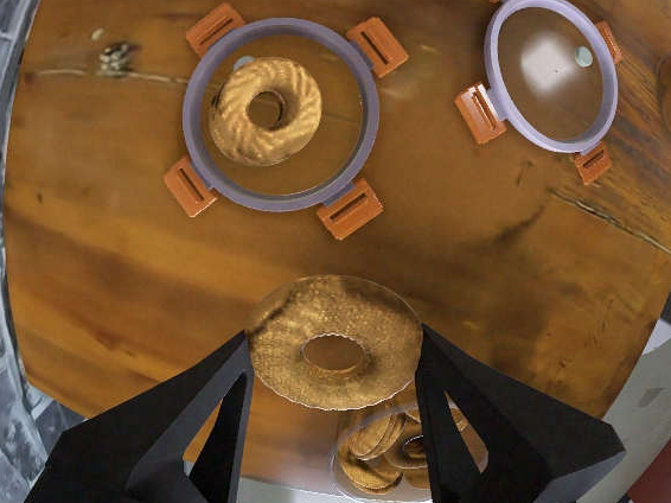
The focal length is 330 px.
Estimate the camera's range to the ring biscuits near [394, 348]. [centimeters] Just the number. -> 10.1
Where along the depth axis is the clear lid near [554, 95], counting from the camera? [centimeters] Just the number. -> 17.7
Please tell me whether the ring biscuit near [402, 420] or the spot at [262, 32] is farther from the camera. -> ring biscuit near [402, 420]
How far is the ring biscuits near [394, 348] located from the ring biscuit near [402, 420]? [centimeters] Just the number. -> 12.6
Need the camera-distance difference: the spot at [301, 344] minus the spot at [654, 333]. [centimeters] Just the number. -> -40.7
